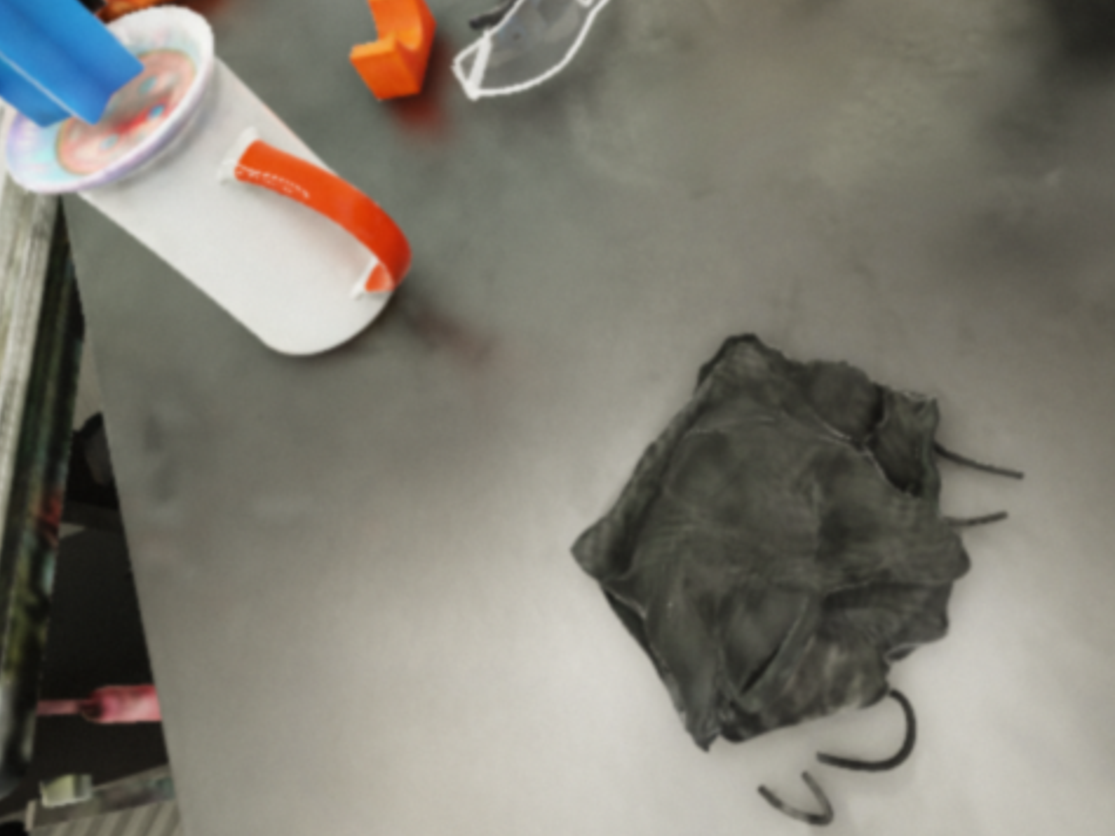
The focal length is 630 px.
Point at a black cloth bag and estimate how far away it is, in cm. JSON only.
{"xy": [757, 576], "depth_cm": 19.9}
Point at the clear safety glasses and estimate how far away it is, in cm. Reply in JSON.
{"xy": [557, 24], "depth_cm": 34.2}
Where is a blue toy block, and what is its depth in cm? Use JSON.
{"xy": [78, 73], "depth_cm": 21.3}
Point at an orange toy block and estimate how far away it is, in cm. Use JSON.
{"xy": [409, 43], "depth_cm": 38.4}
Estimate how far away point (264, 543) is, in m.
0.286
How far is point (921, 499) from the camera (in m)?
0.210
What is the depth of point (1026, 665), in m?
0.198
